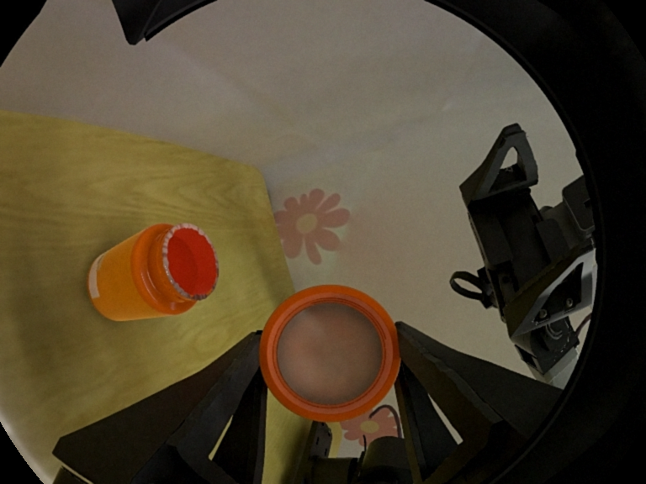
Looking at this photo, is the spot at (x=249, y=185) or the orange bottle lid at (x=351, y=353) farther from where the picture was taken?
The spot at (x=249, y=185).
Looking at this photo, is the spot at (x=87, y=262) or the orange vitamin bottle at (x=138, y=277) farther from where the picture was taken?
The spot at (x=87, y=262).
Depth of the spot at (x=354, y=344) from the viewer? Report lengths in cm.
~9.7 cm.
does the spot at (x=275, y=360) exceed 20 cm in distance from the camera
Nope.
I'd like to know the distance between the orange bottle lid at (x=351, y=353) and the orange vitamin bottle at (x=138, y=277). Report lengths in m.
~0.103 m.
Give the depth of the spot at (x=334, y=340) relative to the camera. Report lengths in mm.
~98 mm.
